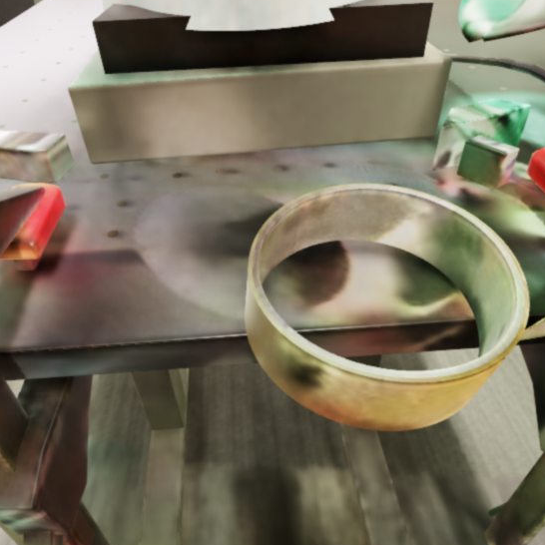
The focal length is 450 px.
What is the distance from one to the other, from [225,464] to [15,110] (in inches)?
33.99

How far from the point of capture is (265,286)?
17.1 cm

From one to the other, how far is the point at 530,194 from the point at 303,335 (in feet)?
0.45

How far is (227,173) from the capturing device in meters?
0.24

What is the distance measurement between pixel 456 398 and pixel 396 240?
7.2 cm

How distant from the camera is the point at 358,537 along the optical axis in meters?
0.88

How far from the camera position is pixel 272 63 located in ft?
0.78

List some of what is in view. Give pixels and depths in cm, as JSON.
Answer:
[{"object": "tape roll", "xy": [379, 407], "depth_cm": 12.2}]

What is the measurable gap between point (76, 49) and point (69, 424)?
0.41 m

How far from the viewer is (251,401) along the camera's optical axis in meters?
1.11

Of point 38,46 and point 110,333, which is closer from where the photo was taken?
point 110,333

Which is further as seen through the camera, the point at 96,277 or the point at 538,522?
the point at 538,522

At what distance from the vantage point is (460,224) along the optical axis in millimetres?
156

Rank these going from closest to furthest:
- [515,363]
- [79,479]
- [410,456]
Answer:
1. [79,479]
2. [410,456]
3. [515,363]

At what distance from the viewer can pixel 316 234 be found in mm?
178

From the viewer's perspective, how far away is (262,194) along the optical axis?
0.22 metres

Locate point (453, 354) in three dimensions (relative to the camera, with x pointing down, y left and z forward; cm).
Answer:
(21.6, -47.5, 120.6)

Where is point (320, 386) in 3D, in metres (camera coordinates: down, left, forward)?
(0.031, -0.013, 0.124)
